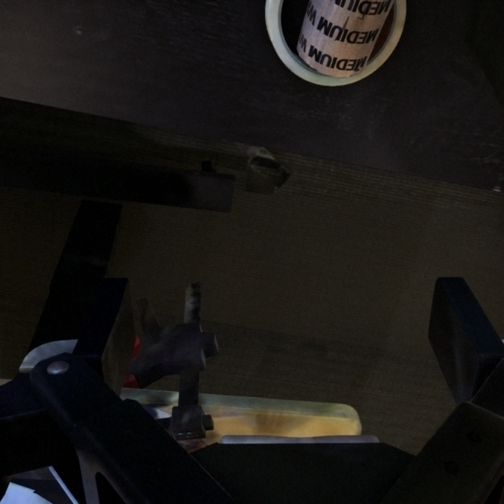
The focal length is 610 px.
What distance is the point at (156, 34) from the camera at? -> 43.1 centimeters
Give the along-axis distance from the fingertip plane to the point at (425, 47). -> 30.9 centimeters
How much up-down offset separates the point at (358, 46) from the TCP's approach line in the tool frame? -> 3.0 centimeters up
How much does the wrist need to advance for the fingertips to be even with the point at (358, 46)? -> 25.0 centimeters
Relative to my fingertips, how far to the side is the point at (425, 47)? -> 11.9 centimeters right
